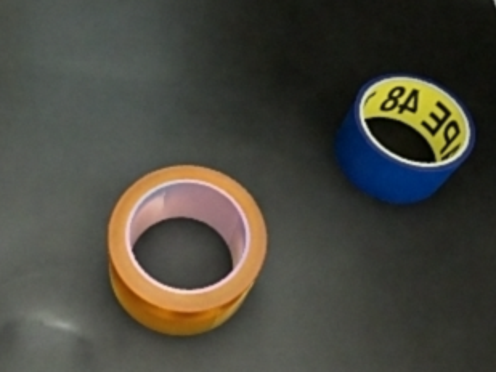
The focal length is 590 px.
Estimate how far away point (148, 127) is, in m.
0.482
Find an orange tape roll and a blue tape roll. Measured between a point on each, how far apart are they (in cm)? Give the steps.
Orange tape roll: pixel (190, 191), depth ≈ 40.5 cm
Blue tape roll: pixel (410, 183), depth ≈ 43.0 cm
Difference in the image plane ≈ 16.1 cm
Depth difference = 43.0 − 40.5 = 2.5 cm
Distance = √(difference in the image plane² + depth difference²) = √(16.1² + 2.5²) = 16.3 cm
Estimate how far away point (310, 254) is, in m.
0.431
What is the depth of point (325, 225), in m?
0.444
